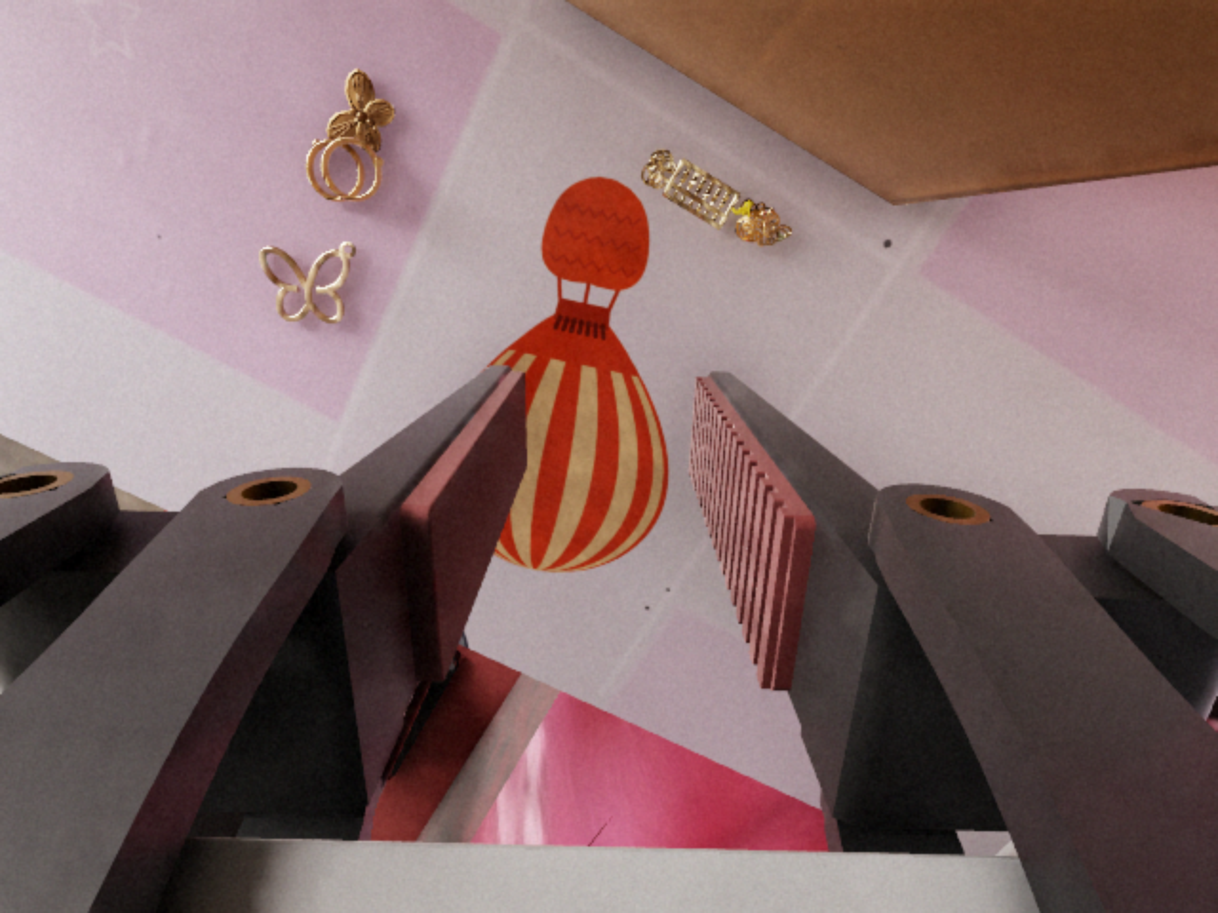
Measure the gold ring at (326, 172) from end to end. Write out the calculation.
Actual size ≈ 1.3 cm
Edge pixels: (331, 189), (372, 148)
Size in the image = √((372 − 331)² + (189 − 148)²) = 58 px
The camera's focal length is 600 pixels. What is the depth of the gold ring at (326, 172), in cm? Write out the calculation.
Depth = focal length × actual size ÷ size in the image = 600 × 1.3 ÷ 58 = 13.4 cm
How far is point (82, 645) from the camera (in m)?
0.029
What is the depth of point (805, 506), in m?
0.062
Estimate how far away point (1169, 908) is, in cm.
1.9
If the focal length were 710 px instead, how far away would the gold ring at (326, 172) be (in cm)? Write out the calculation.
Depth = focal length × actual size ÷ size in the image = 710 × 1.3 ÷ 58 = 15.9 cm
